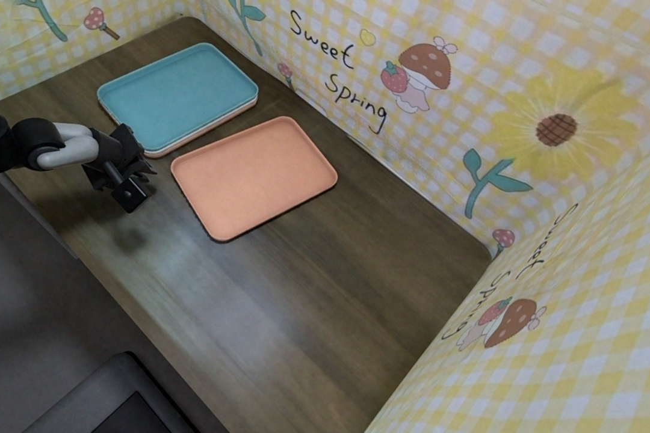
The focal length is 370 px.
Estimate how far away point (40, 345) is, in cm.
124.7
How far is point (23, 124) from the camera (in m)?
0.492
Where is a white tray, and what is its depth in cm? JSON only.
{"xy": [198, 130], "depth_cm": 80.3}
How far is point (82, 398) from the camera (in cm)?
102.8
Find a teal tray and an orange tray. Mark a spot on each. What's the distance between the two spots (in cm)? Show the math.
Teal tray: pixel (182, 96), depth: about 84.7 cm
Orange tray: pixel (261, 154), depth: about 82.2 cm
Difference in the image plane: about 22.7 cm
Depth difference = 84.7 - 82.2 = 2.5 cm
Distance = sqrt(difference in the image plane^2 + depth difference^2) = sqrt(22.7^2 + 2.5^2) = 22.8 cm
